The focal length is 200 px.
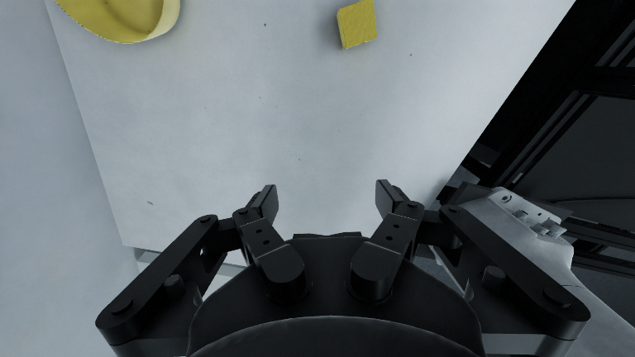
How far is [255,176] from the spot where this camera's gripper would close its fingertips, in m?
0.220

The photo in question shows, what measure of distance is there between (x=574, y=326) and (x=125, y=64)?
1.389 ft

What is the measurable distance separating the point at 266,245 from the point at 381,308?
0.044 metres

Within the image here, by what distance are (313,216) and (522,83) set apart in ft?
2.136

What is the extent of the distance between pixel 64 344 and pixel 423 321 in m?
0.626

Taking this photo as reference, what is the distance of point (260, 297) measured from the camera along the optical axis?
0.203ft

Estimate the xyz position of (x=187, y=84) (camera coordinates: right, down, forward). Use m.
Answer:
(-0.178, -0.128, 0.272)

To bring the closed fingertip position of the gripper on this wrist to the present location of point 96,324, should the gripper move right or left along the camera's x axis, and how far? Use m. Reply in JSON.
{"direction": "left", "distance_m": 0.069}

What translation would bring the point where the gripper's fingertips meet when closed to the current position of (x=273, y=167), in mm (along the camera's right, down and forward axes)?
(-81, -29, 179)

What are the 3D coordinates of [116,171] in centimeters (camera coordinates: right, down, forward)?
(-34.6, -1.2, 34.2)

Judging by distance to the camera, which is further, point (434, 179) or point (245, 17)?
point (434, 179)

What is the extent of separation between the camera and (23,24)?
0.721ft

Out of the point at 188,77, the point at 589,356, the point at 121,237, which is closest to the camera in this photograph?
the point at 589,356

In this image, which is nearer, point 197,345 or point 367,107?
point 197,345

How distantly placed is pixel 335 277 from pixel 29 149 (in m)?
0.415

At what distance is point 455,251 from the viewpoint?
3.92 inches

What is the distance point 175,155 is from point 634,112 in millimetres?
720

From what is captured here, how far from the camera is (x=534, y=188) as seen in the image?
375 millimetres

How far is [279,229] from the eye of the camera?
406mm

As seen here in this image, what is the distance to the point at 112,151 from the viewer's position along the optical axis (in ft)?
1.061

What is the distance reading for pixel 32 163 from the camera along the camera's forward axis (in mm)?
255

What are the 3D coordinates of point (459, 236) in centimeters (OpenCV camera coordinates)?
(6.1, 2.5, 8.6)

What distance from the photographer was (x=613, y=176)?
360mm

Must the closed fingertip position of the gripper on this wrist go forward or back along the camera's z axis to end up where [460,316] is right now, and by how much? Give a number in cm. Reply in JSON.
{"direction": "back", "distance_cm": 10.3}

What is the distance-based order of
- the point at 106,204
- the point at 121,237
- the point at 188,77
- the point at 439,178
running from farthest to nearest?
the point at 121,237
the point at 106,204
the point at 439,178
the point at 188,77

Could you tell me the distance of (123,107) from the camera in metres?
0.288

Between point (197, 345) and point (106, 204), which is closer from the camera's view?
point (197, 345)
